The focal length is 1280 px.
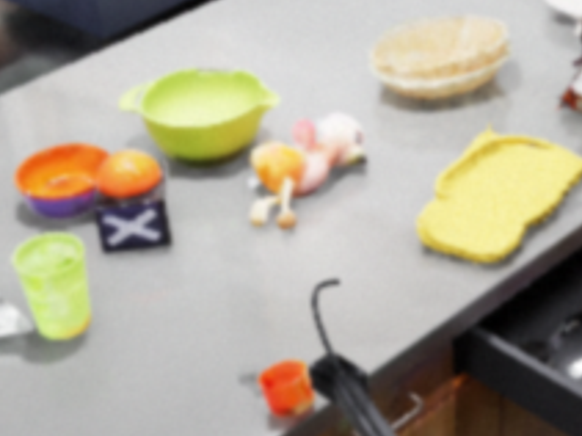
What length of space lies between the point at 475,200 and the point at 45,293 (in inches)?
23.40

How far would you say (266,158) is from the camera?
1.816m

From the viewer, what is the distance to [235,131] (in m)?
1.877

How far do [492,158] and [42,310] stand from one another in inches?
26.51

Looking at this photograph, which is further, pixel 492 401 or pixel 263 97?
pixel 263 97

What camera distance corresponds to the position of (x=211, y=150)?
1885 millimetres

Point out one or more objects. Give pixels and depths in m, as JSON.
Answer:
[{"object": "wicker basket", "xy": [406, 53], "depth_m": 2.108}, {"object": "green cup", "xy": [59, 277], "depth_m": 1.568}]

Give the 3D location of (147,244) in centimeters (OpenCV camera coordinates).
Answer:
(-19.6, 3.6, 176.3)

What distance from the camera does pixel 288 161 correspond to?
1807 millimetres

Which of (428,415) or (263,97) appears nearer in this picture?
(428,415)

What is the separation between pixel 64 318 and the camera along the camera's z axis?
1.608 m

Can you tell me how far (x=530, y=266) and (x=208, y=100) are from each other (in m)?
0.621

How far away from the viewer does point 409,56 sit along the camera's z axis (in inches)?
83.08

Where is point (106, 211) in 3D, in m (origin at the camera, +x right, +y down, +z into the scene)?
(-0.247, -0.010, 1.729)

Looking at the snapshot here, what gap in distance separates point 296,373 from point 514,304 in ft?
1.439

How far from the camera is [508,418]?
1.825 meters

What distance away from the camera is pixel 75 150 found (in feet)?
6.294
